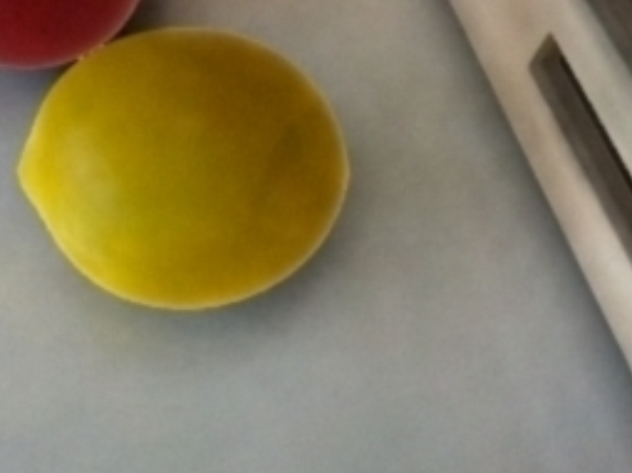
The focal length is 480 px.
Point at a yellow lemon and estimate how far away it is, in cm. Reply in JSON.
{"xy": [241, 167], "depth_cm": 7.2}
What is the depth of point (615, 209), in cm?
10.6
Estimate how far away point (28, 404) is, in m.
0.111
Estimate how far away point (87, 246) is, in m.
0.078
